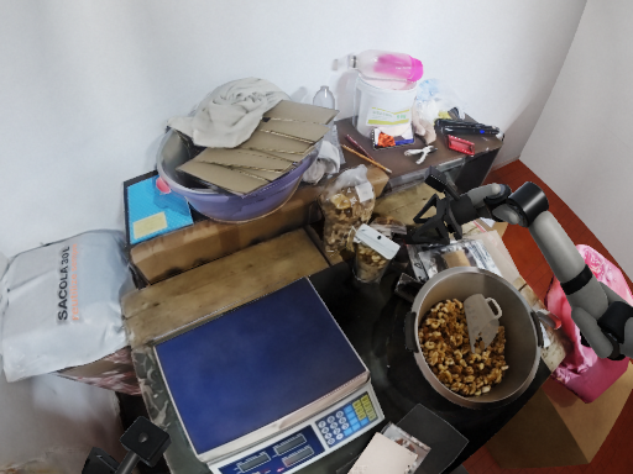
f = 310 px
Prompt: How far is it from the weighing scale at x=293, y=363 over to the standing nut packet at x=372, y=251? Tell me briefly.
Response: About 0.300m, straight-line.

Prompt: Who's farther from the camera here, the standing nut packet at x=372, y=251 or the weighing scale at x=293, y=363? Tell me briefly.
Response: The farther one is the standing nut packet.

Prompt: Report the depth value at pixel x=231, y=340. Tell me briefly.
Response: Approximately 0.522m.

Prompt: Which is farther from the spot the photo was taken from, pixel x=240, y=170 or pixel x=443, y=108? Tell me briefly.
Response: The farther one is pixel x=443, y=108.

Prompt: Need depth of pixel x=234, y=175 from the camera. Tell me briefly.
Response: Somewhere near 0.606m.

